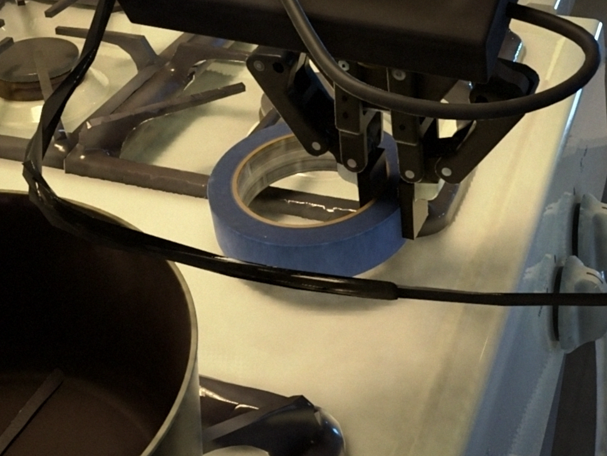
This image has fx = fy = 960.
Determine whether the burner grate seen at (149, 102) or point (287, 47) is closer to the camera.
point (287, 47)
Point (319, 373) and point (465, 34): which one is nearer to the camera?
point (465, 34)
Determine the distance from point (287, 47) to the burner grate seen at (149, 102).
0.335 m
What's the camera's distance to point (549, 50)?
0.702 m
